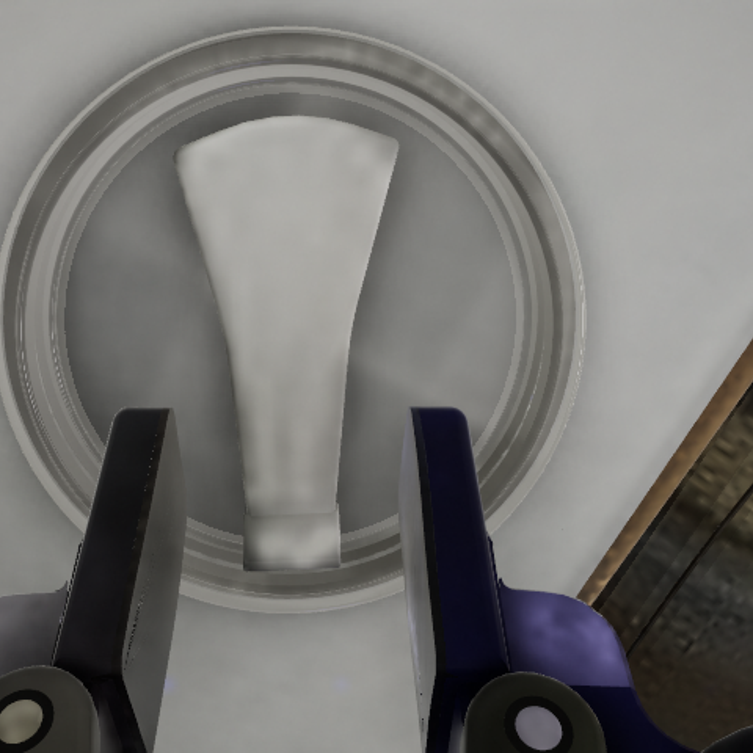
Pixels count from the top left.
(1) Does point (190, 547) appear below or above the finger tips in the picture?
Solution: In the picture, point (190, 547) is below the finger tips.
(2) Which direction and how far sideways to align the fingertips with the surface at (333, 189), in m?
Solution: Maybe 0.006 m to the right.
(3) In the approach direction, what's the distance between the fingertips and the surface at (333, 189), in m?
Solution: About 0.035 m, forward only.
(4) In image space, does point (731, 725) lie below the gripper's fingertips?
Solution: Yes.
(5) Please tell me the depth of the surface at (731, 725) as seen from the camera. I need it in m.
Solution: About 0.231 m.
